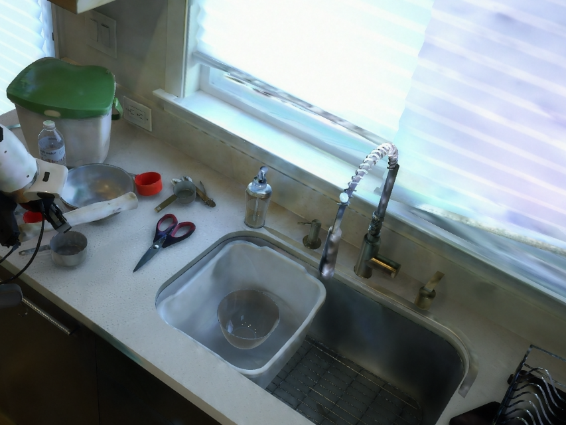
<question>Note to self: check how much farther the glass soap bottle at (x=261, y=203) is from the camera than the black dish rack at (x=521, y=398).</question>
<answer>by 29 cm</answer>
<question>Note to self: check how much farther the red measuring cup at (x=142, y=180) is from the camera than the whitish rolling pin at (x=81, y=214).</question>
<answer>by 39 cm</answer>
<question>What's the depth to the glass bowl at (x=234, y=309)?</question>
<answer>Somewhere near 181 cm.</answer>
<question>What is the true 3D distance from the glass soap bottle at (x=261, y=203) to the glass bowl at (x=234, y=309)?</question>
<answer>It's about 30 cm.</answer>
<question>Let me know the depth of point (x=4, y=162).</question>
<answer>Estimated at 118 cm.</answer>
<question>I'd like the distance from the camera to point (x=154, y=265).</question>
<answer>Point (x=154, y=265) sits about 165 cm away.</answer>
<question>So how far away from us is point (x=104, y=415) in this picture?</question>
<answer>Close to 174 cm.</answer>
<question>Work out how far point (x=355, y=397) is from the camera's viewpoint.</question>
<answer>Depth: 170 cm.</answer>
